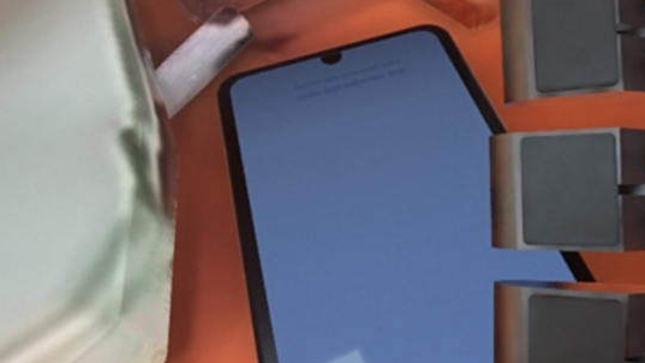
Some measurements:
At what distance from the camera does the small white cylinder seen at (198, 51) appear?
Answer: 22.9 cm
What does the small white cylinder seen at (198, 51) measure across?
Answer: 1.5 cm
